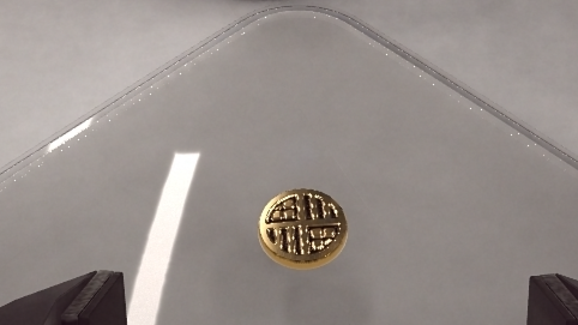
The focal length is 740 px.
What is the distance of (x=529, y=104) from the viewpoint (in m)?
0.359

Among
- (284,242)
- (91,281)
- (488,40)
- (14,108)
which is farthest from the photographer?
(488,40)

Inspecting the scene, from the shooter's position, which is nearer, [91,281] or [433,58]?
[91,281]

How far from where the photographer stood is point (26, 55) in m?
0.386

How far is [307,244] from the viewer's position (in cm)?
27.2

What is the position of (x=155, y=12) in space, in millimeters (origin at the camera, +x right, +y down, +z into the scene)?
(-73, -82, 406)

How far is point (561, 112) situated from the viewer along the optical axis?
0.356 m

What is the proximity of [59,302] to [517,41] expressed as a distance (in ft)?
1.052

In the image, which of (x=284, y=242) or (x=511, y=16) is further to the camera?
(x=511, y=16)

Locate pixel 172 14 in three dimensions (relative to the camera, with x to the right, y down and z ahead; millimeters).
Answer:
(-64, -80, 404)

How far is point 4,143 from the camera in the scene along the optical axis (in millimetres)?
350

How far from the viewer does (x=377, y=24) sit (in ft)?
1.303

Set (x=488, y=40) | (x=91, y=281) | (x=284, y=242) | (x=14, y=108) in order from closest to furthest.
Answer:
1. (x=91, y=281)
2. (x=284, y=242)
3. (x=14, y=108)
4. (x=488, y=40)

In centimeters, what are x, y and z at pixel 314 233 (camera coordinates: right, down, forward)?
(1.0, 2.6, 27.4)

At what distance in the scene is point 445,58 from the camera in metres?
0.380

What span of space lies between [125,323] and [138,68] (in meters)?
0.253

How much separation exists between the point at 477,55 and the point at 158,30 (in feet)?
0.554

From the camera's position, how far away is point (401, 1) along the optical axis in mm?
409

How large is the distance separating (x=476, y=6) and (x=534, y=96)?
7.1 cm

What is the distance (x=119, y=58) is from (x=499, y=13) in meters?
0.205

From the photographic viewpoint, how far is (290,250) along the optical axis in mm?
270

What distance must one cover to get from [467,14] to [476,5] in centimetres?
1.0

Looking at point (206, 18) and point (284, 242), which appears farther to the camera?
point (206, 18)
